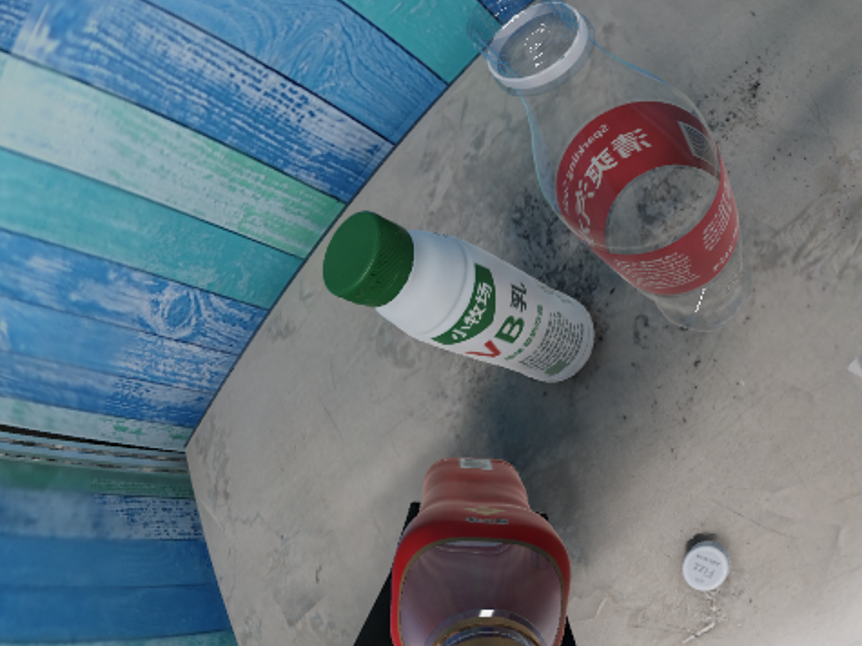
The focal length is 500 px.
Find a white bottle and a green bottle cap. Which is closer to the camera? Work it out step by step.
White bottle: pixel (476, 298), depth ≈ 23.4 cm
Green bottle cap: pixel (356, 271), depth ≈ 19.8 cm
Compare the depths: 19.8 < 23.4
Answer: green bottle cap
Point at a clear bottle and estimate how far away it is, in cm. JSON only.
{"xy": [666, 213], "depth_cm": 14.9}
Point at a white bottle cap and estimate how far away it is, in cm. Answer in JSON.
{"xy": [710, 574], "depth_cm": 25.5}
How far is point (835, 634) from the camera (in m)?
0.208
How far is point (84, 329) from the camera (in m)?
0.511
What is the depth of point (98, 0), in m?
0.270
